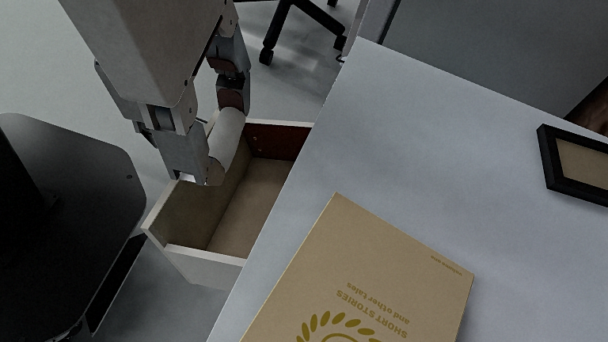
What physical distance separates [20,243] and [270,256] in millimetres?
668

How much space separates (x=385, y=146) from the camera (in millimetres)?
523

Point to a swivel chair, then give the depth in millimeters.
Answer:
(330,23), 1716 millimeters

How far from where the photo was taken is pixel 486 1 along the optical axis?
34.66 inches

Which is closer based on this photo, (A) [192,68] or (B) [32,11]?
(A) [192,68]

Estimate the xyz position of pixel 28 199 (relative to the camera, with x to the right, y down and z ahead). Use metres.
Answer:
(-0.546, 0.056, 0.808)

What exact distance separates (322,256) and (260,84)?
1298 millimetres

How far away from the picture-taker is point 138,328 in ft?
3.311

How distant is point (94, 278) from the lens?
81.3 cm

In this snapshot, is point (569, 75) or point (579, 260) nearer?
point (579, 260)

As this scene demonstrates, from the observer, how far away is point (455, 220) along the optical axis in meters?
0.478

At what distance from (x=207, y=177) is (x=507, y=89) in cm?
87.9

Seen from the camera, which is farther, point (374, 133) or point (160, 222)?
point (160, 222)

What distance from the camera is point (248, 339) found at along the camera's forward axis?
0.315 meters

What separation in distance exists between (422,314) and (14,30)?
1737 mm

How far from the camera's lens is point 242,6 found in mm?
1845

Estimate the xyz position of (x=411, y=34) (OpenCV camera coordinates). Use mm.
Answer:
(260, -331, 992)

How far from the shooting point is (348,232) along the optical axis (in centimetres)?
38.8
